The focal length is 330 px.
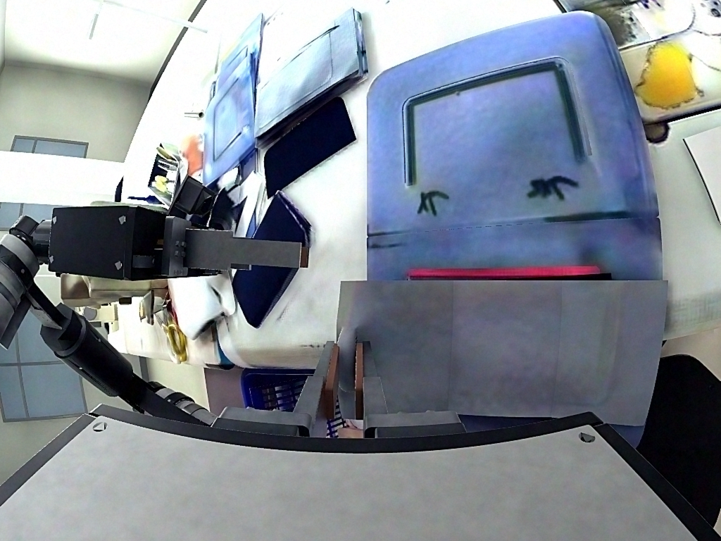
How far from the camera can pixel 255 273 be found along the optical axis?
1.200 feet

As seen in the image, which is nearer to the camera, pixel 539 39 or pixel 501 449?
pixel 501 449

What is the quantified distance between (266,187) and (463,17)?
27.3 cm

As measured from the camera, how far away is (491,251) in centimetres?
19.2

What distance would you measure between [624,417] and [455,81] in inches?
9.68

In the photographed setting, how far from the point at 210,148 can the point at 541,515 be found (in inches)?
21.37

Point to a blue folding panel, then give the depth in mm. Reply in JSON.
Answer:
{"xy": [490, 134], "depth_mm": 190}

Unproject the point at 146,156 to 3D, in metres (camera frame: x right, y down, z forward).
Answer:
(-0.766, -0.409, 0.945)

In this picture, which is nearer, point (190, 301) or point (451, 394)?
point (451, 394)

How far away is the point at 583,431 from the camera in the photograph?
0.200 feet

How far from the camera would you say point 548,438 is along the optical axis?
0.061 meters

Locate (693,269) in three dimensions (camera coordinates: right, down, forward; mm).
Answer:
(178, -1, 110)

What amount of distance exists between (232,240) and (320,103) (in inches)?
7.11

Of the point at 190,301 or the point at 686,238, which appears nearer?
the point at 686,238

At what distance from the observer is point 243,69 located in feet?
1.357

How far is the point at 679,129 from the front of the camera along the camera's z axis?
0.109 meters

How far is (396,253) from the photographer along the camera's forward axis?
0.240 meters

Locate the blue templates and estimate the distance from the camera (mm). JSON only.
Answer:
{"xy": [223, 148], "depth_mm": 424}

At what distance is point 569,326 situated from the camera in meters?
0.155
